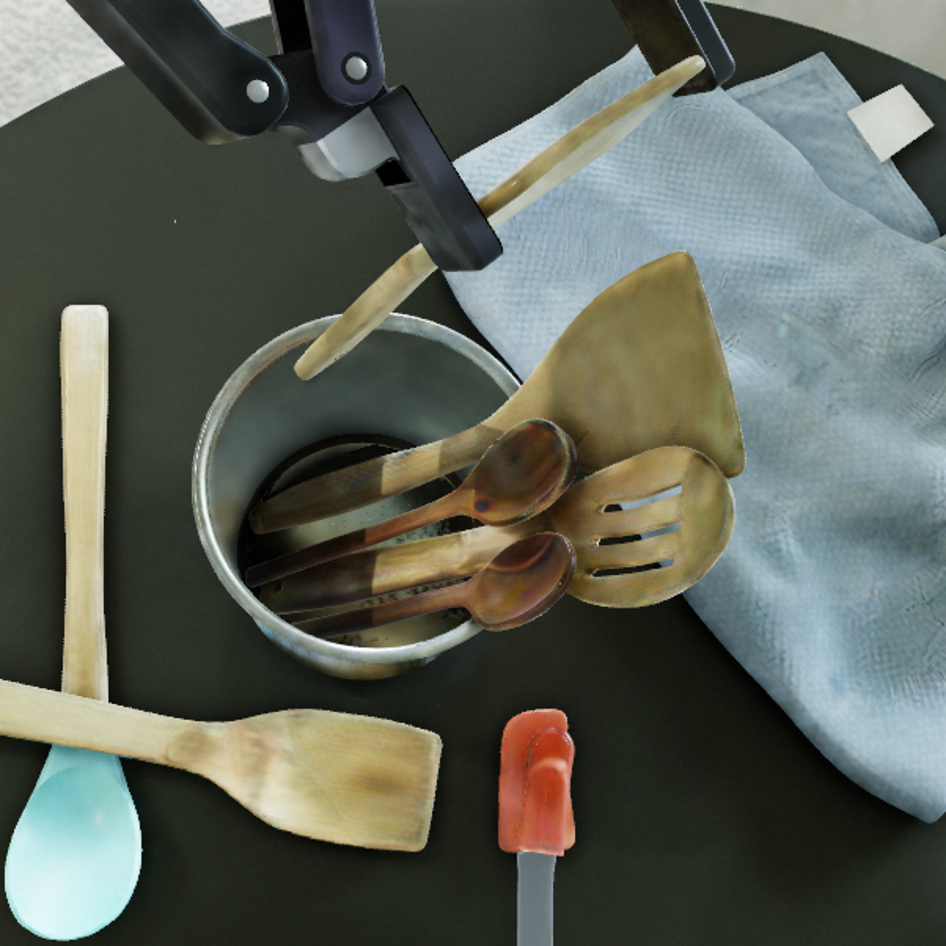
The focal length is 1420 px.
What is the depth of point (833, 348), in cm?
77.8
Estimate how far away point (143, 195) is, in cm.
74.3
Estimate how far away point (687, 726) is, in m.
0.74
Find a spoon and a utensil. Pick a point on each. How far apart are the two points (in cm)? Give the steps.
Spoon: at (77, 811), depth ≈ 66.2 cm
Utensil: at (528, 827), depth ≈ 69.8 cm
Gap in the image plane ≈ 20.8 cm
Depth gap = 69.8 − 66.2 = 3.6 cm
Distance = √(gap in the image plane² + depth gap²) = √(20.8² + 3.6²) = 21.1 cm
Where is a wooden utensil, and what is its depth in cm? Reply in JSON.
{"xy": [641, 104], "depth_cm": 28.2}
